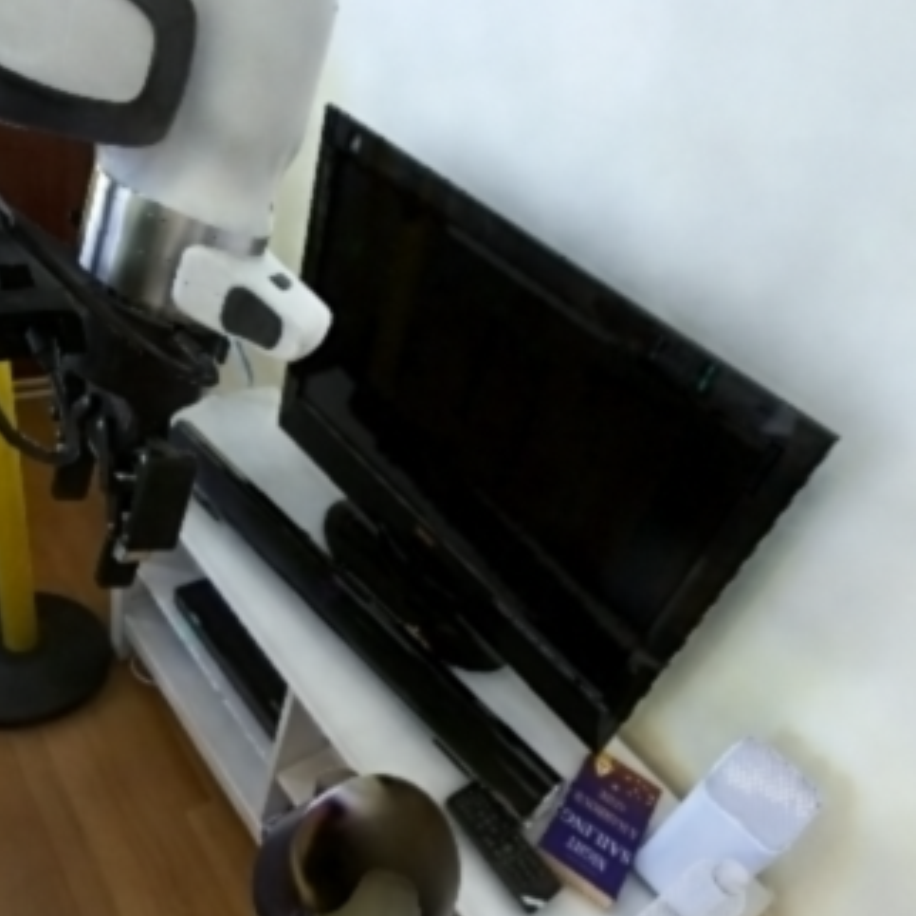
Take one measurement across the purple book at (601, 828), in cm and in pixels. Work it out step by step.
Real size ≈ 10.4 cm
Opposite edges: (560, 806), (636, 847)
Size in pixels = √((636 − 560)² + (847 − 806)²) = 86 px
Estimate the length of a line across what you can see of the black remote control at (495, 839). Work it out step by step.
Real size ≈ 15.7 cm
Opposite edges: (457, 791), (545, 901)
Size in pixels = √((545 − 457)² + (901 − 791)²) = 141 px
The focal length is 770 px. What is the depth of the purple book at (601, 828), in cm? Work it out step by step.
Depth = focal length × real size / size in pixels = 770 × 10.4 / 86 = 93.1 cm
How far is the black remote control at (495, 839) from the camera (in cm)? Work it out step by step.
Depth = focal length × real size / size in pixels = 770 × 15.7 / 141 = 85.7 cm
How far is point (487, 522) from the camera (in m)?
1.047
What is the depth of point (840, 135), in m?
0.717
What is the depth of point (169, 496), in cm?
40.8
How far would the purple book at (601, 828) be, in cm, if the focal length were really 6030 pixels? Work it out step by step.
Depth = focal length × real size / size in pixels = 6030 × 10.4 / 86 = 729.2 cm
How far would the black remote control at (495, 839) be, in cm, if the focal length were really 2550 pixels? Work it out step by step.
Depth = focal length × real size / size in pixels = 2550 × 15.7 / 141 = 283.9 cm
